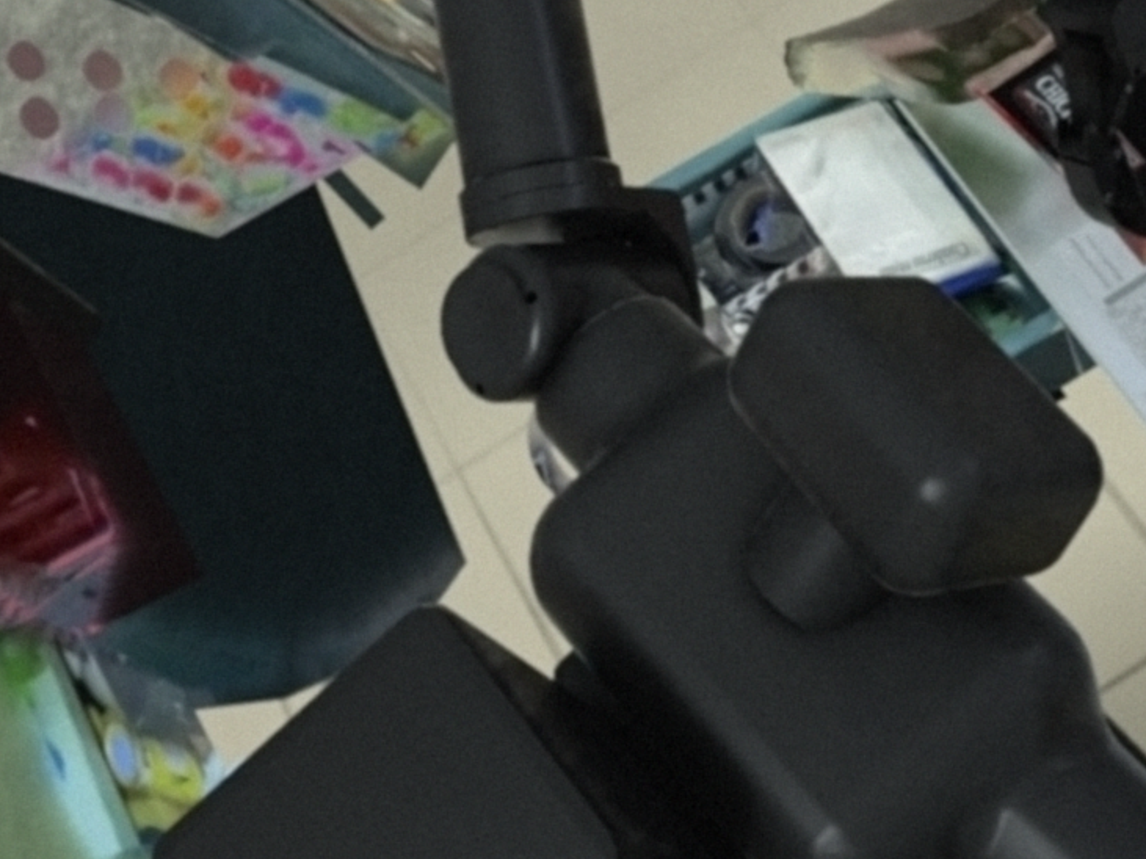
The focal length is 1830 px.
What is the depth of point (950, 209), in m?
1.320
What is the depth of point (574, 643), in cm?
87.3
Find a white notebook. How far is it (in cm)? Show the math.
Location: (866, 202)
Edge pixels: (829, 252), (935, 166)
Size in the image = √((935 − 829)² + (252 − 166)²) = 136 px
Real size ≈ 10.4 cm
Distance = focal length × real size ÷ size in the image = 1830 × 10.4 ÷ 136 = 139.9 cm
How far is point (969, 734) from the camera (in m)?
0.783
